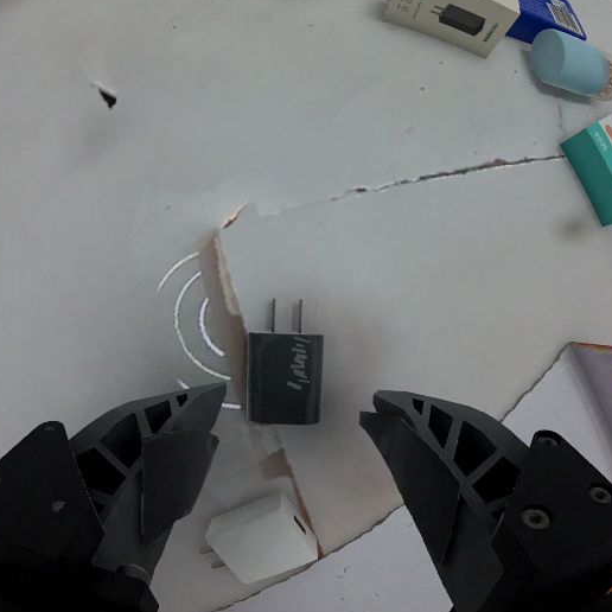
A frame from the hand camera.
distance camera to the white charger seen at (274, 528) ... 15.2 centimeters.
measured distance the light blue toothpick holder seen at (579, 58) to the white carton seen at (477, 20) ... 7.9 centimeters.
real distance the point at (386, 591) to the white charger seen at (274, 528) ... 10.6 centimeters.
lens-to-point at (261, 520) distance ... 15.2 centimeters.
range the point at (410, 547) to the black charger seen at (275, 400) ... 13.5 centimeters.
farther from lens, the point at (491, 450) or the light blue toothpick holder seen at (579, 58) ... The light blue toothpick holder seen at (579, 58).
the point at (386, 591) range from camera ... 17.3 centimeters.
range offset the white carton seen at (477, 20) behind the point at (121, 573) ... 11.3 centimeters.
